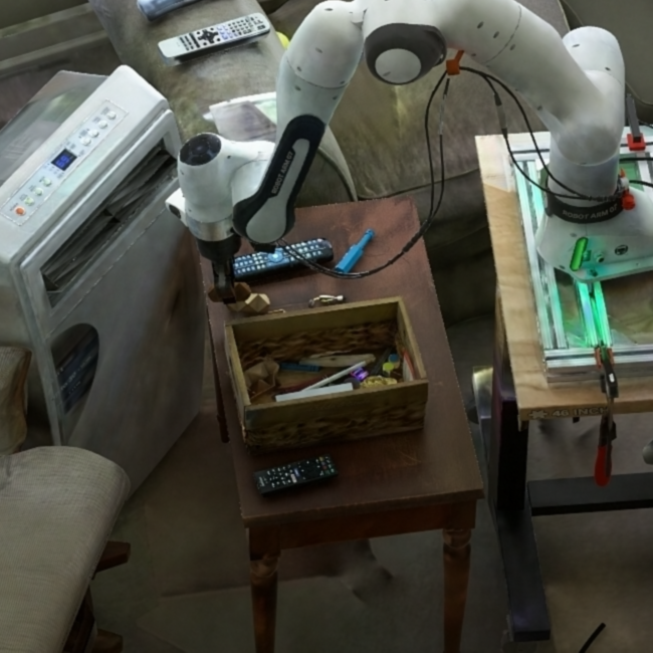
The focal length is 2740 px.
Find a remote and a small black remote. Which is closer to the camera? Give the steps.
Remote: at (245, 29), depth ≈ 492.7 cm
Small black remote: at (312, 472), depth ≈ 441.5 cm
Depths: 441.5 < 492.7
Closer to the camera: small black remote
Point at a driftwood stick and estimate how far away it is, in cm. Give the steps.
Position in the image: (347, 361)
Opposite edges: (298, 363), (370, 359)
Apparent size = sqrt((370 - 298)^2 + (363 - 359)^2) = 72 px
Real size ≈ 12.1 cm
Depth = focal length * real size / apparent size = 2740 * 12.1 / 72 = 460.5 cm
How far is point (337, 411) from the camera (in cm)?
441.7
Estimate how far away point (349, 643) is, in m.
4.91
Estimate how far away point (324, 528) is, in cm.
444.2
